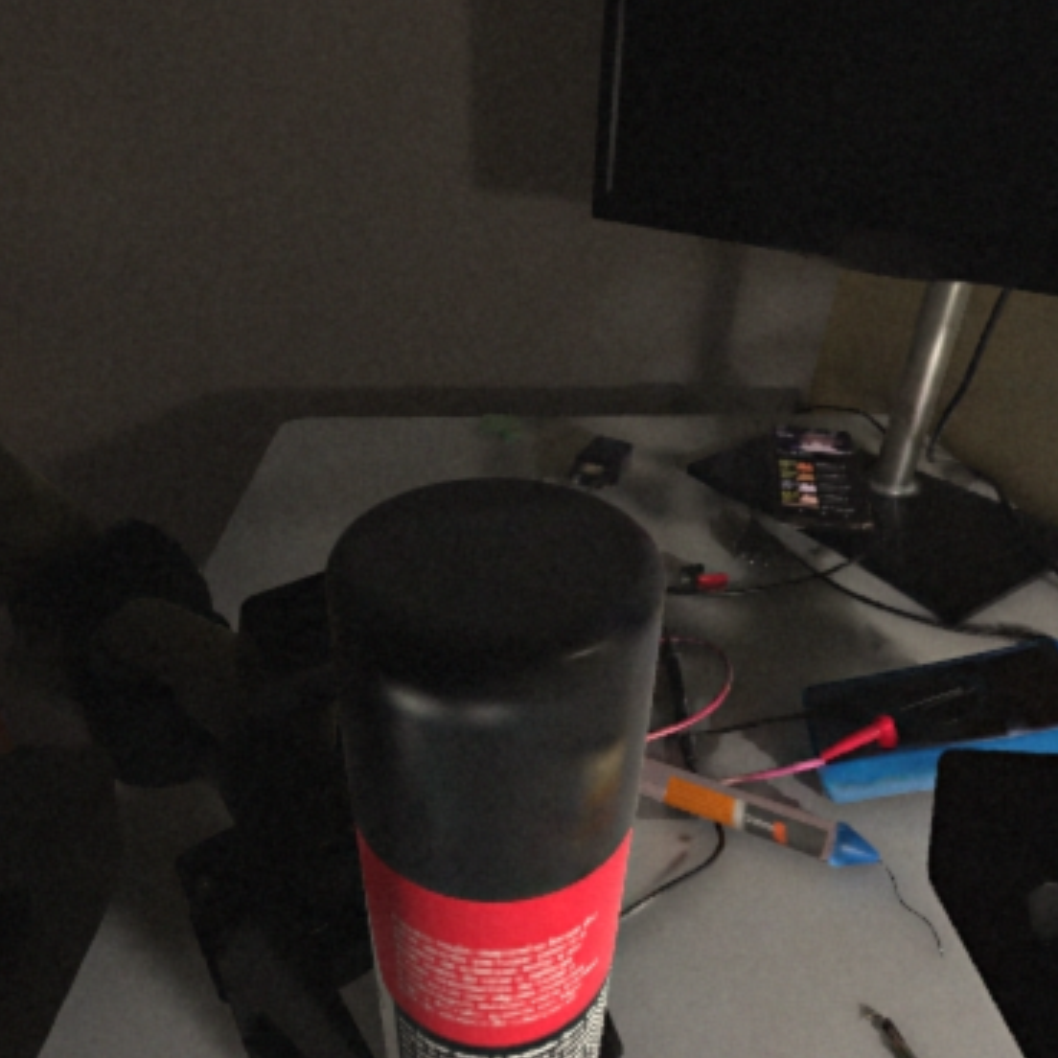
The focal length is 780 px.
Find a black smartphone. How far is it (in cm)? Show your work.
Pixel: (812, 475)
Endpoints: (771, 480), (862, 480)
Size in the image = 862 - 771 = 91 px
Actual size ≈ 7.5 cm
Depth = focal length * actual size / size in the image = 780 * 7.5 / 91 = 64.3 cm
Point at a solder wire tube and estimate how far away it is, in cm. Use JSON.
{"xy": [769, 815], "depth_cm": 36.5}
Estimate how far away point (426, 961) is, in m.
0.14
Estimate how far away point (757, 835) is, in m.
0.37
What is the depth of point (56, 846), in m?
0.07
